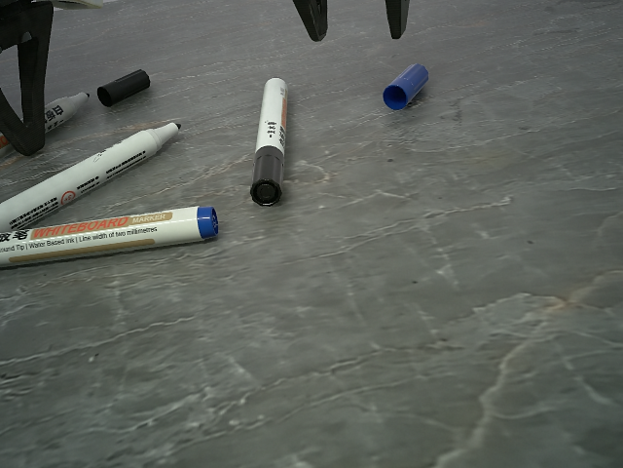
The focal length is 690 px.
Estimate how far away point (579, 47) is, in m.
0.408
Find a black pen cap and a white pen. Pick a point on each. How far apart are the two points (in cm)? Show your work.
Black pen cap: at (270, 178), depth ≈ 28.8 cm
White pen: at (274, 124), depth ≈ 33.9 cm
Gap across the image ≈ 3.1 cm
Depth gap = 33.9 − 28.8 = 5.1 cm
Straight-line distance = √(gap across the image² + depth gap²) = √(3.1² + 5.1²) = 6.0 cm
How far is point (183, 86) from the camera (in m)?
0.458
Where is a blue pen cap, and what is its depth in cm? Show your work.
Pixel: (416, 76)
Opposite edges: (397, 78), (414, 95)
Apparent size = √((414 − 397)² + (95 − 78)²) = 24 px
Physical size ≈ 1.3 cm
Depth = focal length × physical size / apparent size = 690 × 1.3 / 24 = 37.4 cm
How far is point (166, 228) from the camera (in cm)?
27.1
